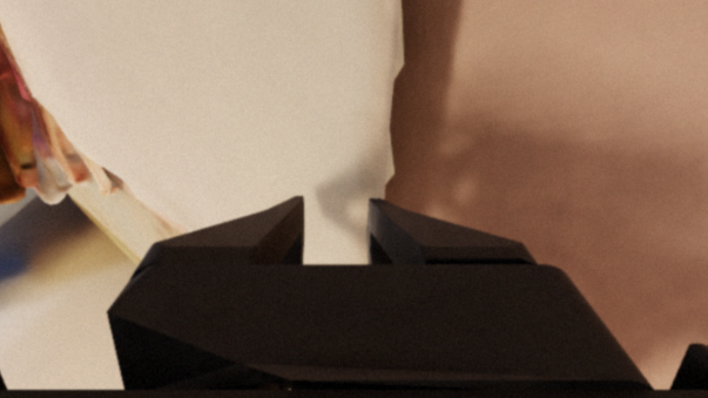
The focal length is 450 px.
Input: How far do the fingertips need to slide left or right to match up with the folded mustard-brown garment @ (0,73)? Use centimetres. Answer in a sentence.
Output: The lateral move that lines the hand up with the folded mustard-brown garment @ (0,73) is 27.6 centimetres to the left.
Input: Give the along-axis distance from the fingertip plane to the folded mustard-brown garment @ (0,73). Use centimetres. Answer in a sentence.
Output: Projected onto the approach axis, the distance from the fingertips to the folded mustard-brown garment @ (0,73) comes to 23.9 centimetres.
